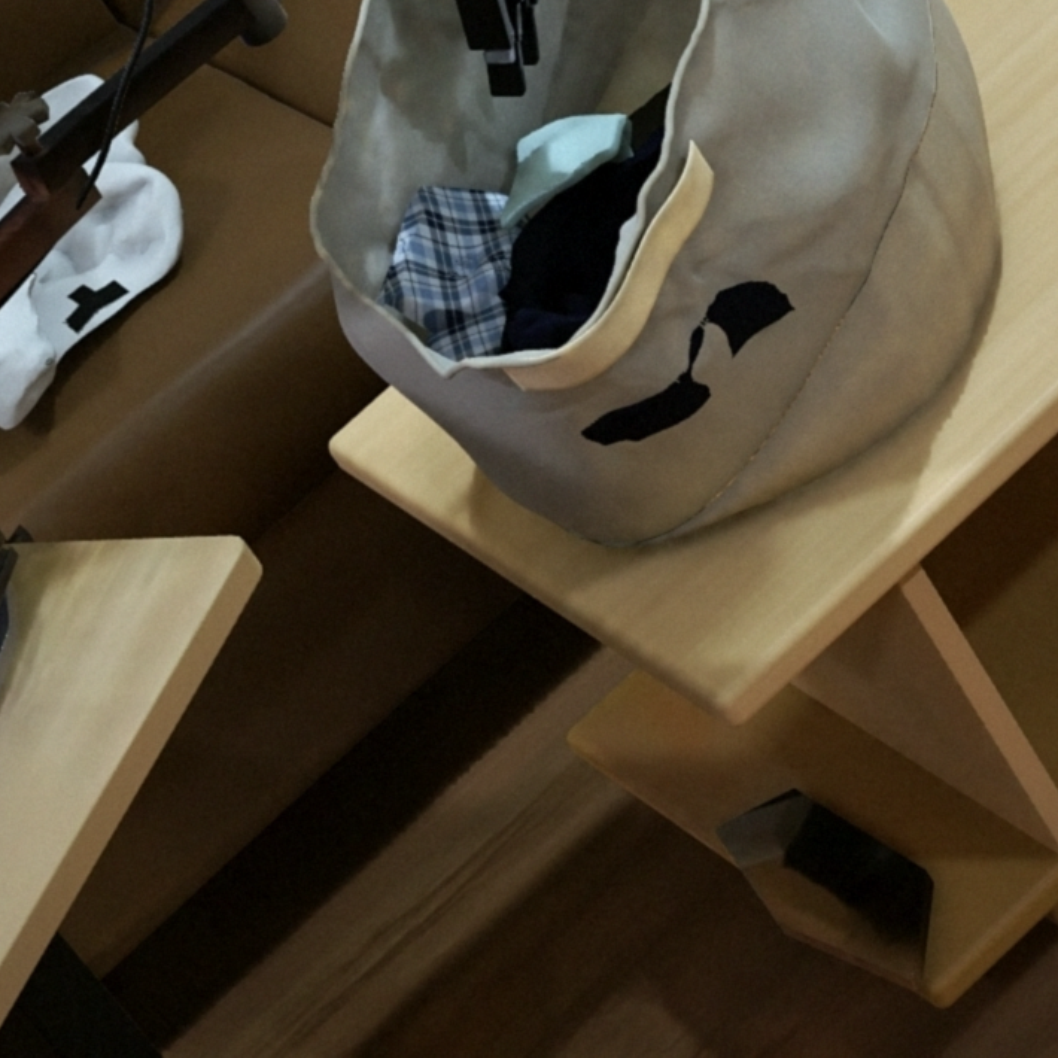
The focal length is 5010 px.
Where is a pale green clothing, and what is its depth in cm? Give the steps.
Position in the image: (598, 142)
Opposite edges: (512, 186), (627, 117)
Size in the image = sqrt((627 - 512)^2 + (186 - 117)^2) = 134 px
Actual size: about 8.7 cm
Distance from the camera = focal length * actual size / size in the image = 5010 * 8.7 / 134 = 325.3 cm
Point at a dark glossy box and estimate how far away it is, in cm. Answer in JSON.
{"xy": [835, 896], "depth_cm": 335.0}
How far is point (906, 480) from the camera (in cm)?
312.8
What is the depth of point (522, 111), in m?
3.236
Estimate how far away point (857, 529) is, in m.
3.117
